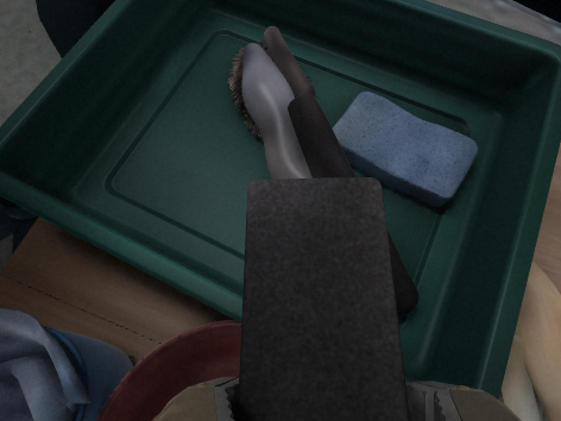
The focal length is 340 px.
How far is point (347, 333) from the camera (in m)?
0.11
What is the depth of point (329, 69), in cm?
32.7
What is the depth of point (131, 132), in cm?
30.1
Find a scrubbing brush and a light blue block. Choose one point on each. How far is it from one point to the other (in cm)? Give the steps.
Scrubbing brush: pixel (302, 142), depth ≈ 23.9 cm
Light blue block: pixel (395, 142), depth ≈ 27.7 cm
Offset in the image plane ≈ 7.6 cm
Depth offset = 27.7 − 23.9 = 3.8 cm
Distance = √(offset in the image plane² + depth offset²) = √(7.6² + 3.8²) = 8.5 cm
